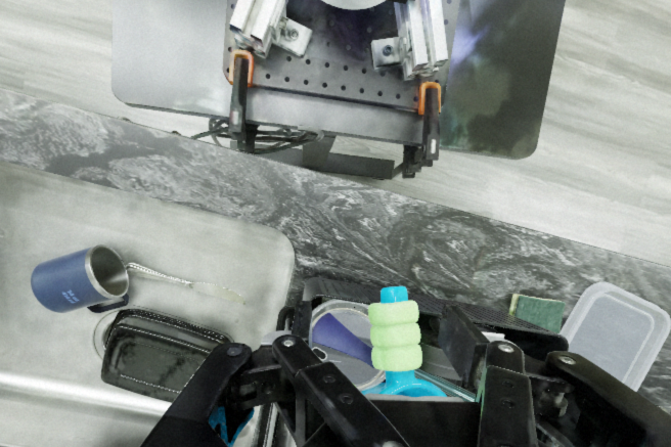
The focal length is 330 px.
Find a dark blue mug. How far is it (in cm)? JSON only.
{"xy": [78, 284], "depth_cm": 48.6}
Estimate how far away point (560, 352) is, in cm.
11.8
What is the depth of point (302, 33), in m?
0.42
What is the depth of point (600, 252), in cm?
47.6
